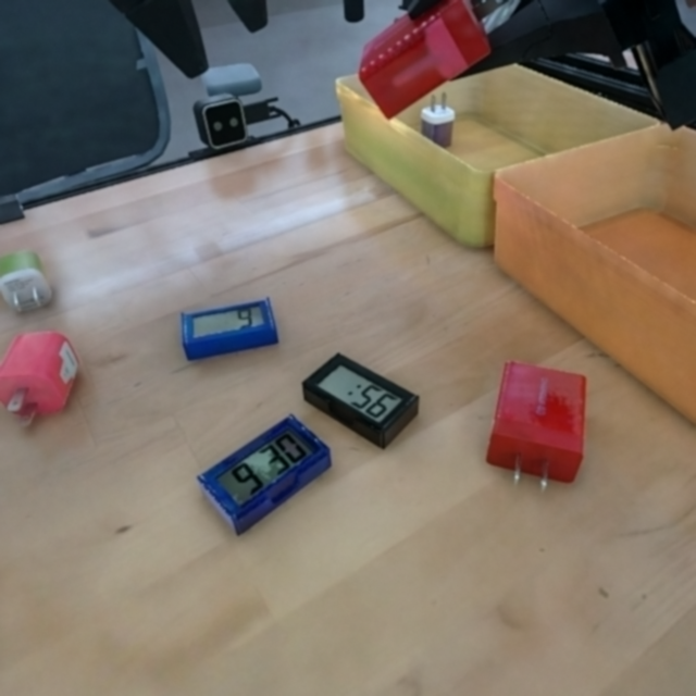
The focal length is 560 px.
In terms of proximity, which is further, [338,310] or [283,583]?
[338,310]

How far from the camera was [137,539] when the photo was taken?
272mm

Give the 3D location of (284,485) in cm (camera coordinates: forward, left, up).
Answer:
(28.0, 3.2, -6.9)

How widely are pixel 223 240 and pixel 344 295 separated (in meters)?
0.131

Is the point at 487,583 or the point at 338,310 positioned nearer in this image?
the point at 487,583

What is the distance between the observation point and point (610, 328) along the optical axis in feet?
1.117

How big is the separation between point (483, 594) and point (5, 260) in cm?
38.8

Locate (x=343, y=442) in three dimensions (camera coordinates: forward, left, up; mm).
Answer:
(312, 3, -52)

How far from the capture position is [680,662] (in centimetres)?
22.3

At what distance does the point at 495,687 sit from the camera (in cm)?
22.0

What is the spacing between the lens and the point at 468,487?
287 mm

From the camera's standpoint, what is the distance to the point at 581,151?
42.1cm

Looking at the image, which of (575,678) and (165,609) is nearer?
(575,678)

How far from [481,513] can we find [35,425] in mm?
257

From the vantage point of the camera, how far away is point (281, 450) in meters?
0.292

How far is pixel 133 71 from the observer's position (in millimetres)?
1230

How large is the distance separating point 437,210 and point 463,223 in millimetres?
36
